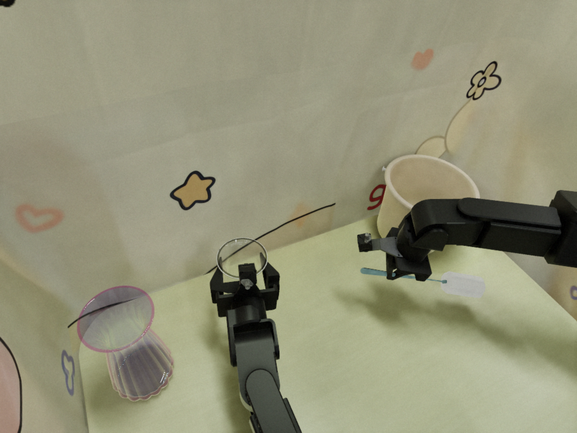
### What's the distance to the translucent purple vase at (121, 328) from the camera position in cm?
61.2

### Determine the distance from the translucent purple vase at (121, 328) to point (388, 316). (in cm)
53.5

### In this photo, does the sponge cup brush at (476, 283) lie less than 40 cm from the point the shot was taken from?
No

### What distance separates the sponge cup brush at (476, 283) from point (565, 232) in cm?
21.8

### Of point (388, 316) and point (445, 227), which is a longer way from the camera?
point (388, 316)

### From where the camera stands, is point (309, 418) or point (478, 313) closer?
point (309, 418)

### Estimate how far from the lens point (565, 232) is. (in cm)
55.9

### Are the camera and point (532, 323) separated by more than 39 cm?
Yes

